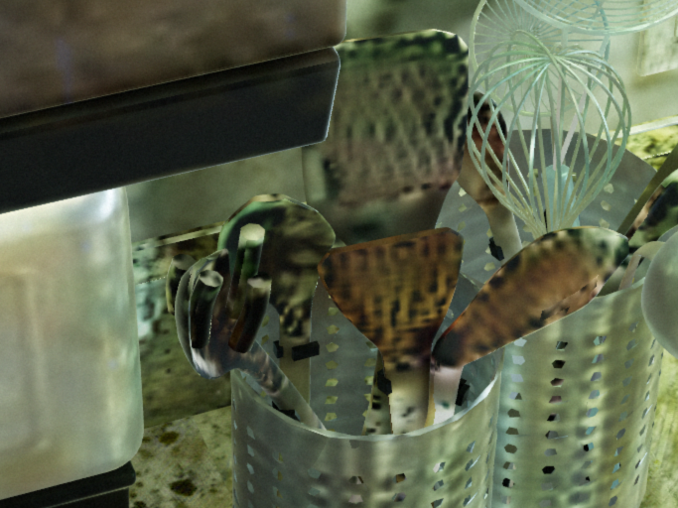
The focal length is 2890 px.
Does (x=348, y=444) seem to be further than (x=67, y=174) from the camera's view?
Yes

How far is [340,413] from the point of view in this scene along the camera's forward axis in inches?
54.40

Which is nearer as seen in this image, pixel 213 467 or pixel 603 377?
pixel 603 377

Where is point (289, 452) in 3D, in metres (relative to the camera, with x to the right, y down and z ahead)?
(-0.021, 0.086, 1.243)

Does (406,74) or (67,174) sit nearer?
(67,174)

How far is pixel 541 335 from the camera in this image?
1.30 meters

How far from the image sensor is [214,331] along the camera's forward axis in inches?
46.50

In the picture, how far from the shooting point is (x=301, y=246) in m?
1.24

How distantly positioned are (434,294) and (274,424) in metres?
0.09

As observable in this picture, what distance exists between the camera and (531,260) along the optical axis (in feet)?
4.09

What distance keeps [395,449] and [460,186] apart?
5.91 inches

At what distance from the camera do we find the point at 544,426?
4.404 feet

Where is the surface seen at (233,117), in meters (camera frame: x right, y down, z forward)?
(-0.031, -0.041, 0.861)

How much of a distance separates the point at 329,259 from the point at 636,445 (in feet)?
0.74

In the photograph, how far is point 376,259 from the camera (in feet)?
4.07

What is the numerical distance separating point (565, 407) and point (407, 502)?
0.379 feet

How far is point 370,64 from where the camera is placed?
1.23m
